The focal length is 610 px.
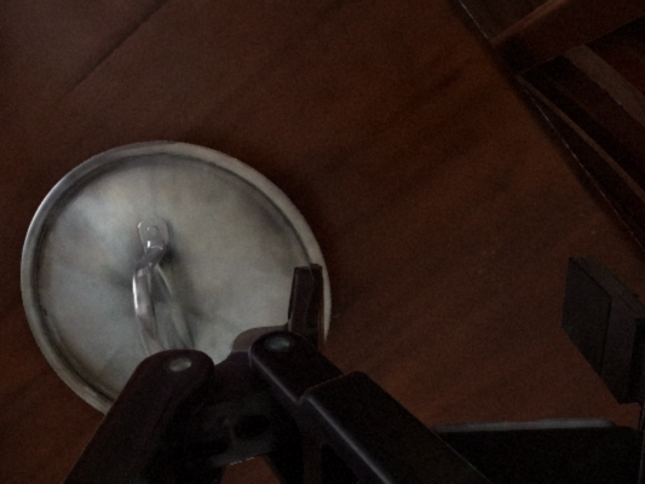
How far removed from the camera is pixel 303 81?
377 millimetres

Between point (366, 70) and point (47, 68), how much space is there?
7.83 inches

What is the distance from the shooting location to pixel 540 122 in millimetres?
371

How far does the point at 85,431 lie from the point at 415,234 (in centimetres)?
27.8

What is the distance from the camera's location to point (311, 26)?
1.210 feet

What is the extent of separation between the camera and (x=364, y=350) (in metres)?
0.417

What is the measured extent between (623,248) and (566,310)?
25.5 centimetres

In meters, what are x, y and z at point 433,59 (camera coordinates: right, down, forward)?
(0.067, -0.110, 0.367)

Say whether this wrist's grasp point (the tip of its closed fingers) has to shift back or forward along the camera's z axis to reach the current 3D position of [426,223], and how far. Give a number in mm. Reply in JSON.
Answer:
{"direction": "forward", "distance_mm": 219}

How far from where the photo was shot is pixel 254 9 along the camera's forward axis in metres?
0.369

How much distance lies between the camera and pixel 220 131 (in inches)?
15.31

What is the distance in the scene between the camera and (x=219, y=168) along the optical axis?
0.358 m

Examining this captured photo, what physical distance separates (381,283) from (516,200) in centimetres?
10.1

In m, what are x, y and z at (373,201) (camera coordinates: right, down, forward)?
(0.033, -0.026, 0.391)

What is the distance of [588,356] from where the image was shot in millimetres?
151

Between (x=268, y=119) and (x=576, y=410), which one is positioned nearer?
(x=268, y=119)

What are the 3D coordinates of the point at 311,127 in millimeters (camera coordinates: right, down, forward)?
(-7, -71, 383)

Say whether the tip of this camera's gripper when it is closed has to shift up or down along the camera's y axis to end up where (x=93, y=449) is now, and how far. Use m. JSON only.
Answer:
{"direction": "down", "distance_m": 0.020}

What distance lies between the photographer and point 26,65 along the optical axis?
0.389m

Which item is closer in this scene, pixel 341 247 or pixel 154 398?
pixel 154 398

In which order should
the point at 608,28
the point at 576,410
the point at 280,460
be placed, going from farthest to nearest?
the point at 576,410
the point at 608,28
the point at 280,460

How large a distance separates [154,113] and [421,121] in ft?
0.550

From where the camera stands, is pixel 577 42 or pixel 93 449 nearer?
pixel 93 449

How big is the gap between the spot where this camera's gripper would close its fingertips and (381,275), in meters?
0.231

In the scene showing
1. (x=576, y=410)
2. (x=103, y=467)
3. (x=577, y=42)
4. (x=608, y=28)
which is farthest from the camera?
(x=576, y=410)

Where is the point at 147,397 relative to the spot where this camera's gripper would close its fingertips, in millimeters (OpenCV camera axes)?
(-63, 15, -66)

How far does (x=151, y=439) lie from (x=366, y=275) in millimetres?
313
